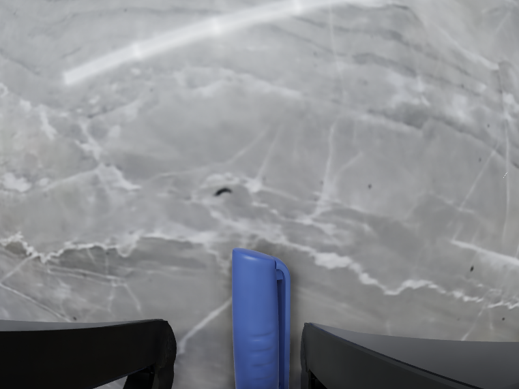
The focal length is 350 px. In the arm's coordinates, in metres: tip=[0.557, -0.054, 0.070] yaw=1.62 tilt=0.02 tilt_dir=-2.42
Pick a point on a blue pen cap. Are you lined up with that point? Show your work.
Blue pen cap: at (272, 356)
Where the gripper would land: (238, 327)
Gap right in the picture ≈ 0.010 m
Gap up in the picture ≈ -0.009 m
Picture right, in the arm's axes = (cos(yaw), sin(yaw)) = (cos(1.62), sin(1.62)) = (-0.049, 0.999)
Picture up, in the arm's axes = (-sin(yaw), cos(yaw)) = (-0.999, -0.049)
Move = gap right · picture right + gap up · picture up = 0.010 · (-0.049, 0.999) + (-0.009) · (-0.999, -0.049) = (0.009, 0.010) m
Goal = tip + move = (0.557, -0.054) + (0.009, 0.010) = (0.566, -0.044) m
Distance to move = √(0.009² + 0.010²) = 0.013 m
Lined up (within 0.02 m)? 0.013 < 0.02, so yes
